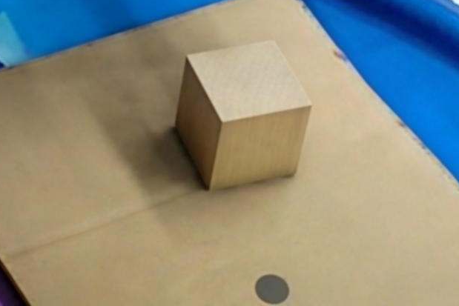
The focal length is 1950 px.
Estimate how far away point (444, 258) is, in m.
1.169
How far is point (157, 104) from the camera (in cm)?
123.8
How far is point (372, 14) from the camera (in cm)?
134.7
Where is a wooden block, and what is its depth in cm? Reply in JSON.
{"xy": [230, 95], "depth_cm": 116.5}
